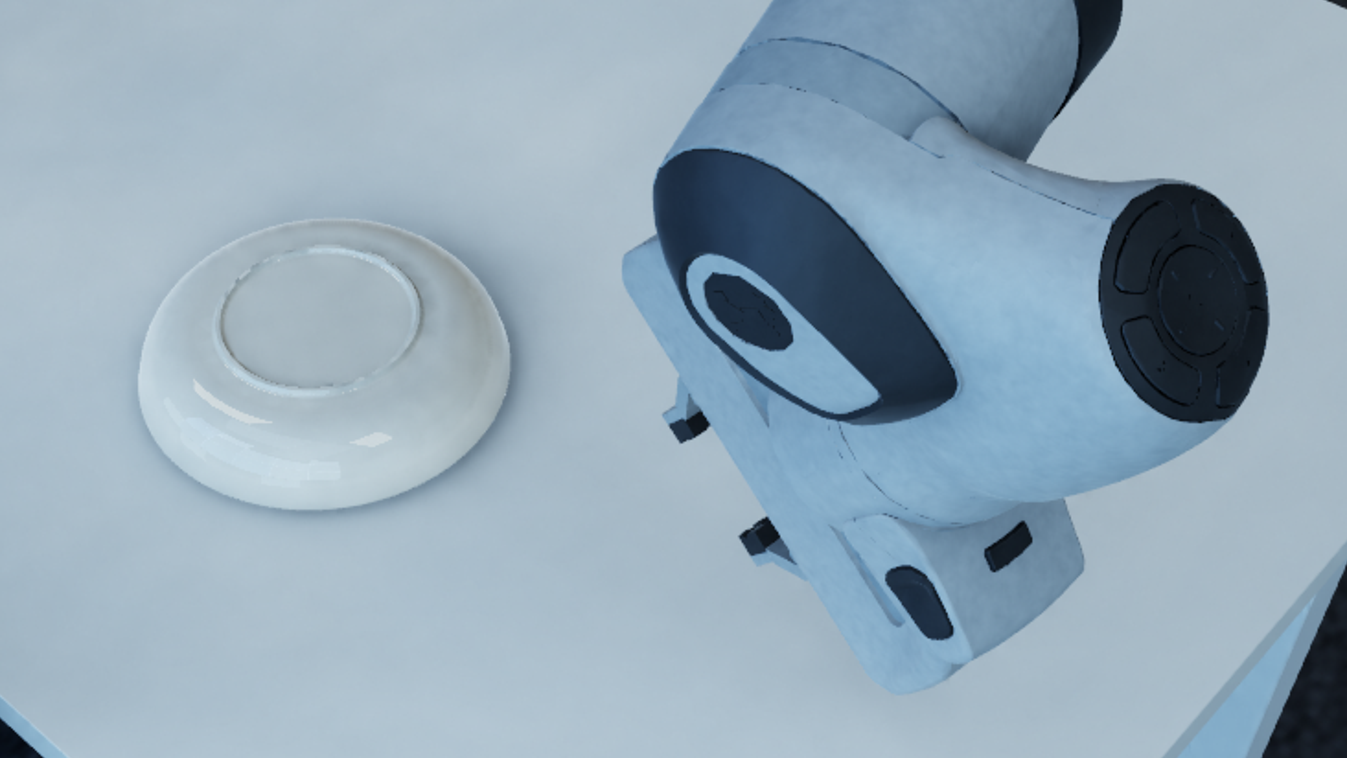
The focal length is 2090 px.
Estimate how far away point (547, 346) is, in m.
1.023
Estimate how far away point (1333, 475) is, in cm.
94.8
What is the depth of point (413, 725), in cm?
87.9
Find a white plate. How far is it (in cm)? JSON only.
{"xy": [273, 333], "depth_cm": 98.8}
